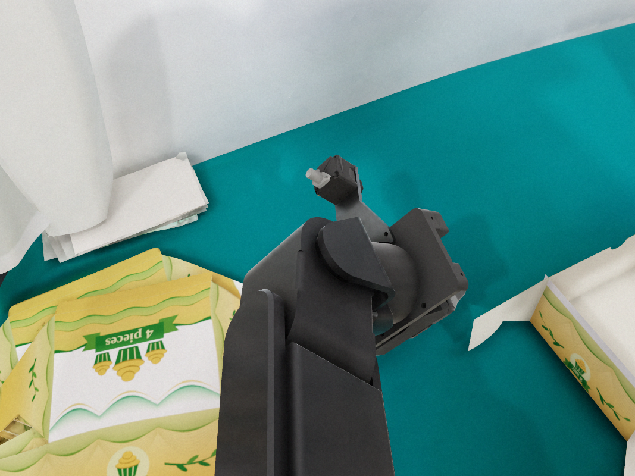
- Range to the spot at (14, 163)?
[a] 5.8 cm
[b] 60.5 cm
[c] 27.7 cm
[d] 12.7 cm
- b
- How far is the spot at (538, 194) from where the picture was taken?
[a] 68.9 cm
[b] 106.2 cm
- a
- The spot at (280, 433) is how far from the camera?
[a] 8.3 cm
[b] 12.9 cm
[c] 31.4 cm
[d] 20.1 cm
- c
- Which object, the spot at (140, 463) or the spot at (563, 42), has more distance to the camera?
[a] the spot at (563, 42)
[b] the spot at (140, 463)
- a
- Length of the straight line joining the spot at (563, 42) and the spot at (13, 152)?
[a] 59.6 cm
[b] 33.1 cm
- a
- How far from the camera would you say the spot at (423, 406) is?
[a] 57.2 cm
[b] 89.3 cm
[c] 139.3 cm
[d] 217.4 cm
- a
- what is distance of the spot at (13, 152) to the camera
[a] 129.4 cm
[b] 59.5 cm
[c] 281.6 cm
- b
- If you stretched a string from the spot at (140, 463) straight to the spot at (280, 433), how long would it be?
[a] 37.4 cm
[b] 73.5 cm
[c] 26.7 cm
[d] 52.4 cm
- c
